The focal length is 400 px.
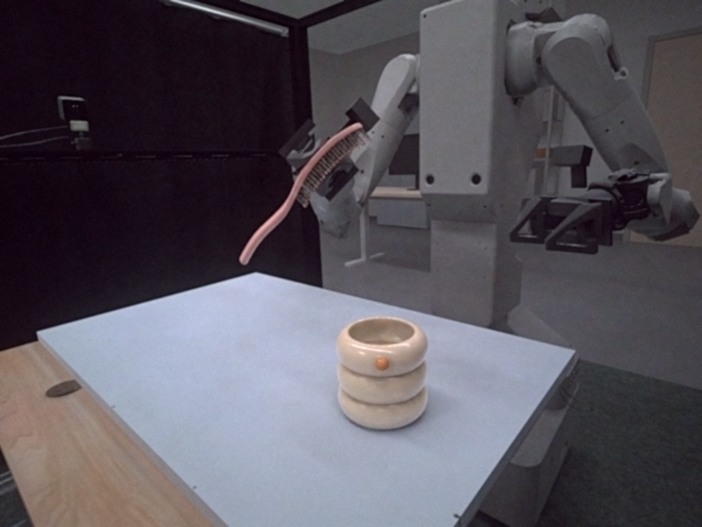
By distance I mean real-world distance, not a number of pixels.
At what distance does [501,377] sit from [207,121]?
166.1cm

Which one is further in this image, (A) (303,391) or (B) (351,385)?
(A) (303,391)

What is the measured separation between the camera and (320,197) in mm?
747

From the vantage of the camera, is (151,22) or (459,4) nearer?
(459,4)

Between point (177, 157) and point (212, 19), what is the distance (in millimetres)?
679

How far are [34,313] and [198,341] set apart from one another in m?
1.123

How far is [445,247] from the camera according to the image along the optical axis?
42.41 inches

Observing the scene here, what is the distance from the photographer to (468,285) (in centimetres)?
105.7

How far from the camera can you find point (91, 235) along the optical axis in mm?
1510

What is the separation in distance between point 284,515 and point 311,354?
11.46 inches

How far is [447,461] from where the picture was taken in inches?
15.12

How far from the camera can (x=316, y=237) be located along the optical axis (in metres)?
2.084

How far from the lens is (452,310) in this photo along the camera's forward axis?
1.104m

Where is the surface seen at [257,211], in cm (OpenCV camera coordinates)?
(-47.0, -26.0, 200.6)

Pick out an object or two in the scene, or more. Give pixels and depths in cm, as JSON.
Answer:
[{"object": "cream ringed cup", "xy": [380, 383], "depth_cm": 41.6}, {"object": "pink hairbrush", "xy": [268, 226], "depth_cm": 49.3}]

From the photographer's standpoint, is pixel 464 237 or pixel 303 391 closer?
pixel 303 391

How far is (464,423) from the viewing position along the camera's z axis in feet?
1.440

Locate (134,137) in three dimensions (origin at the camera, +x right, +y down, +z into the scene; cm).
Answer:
(-84.6, -49.1, 155.6)
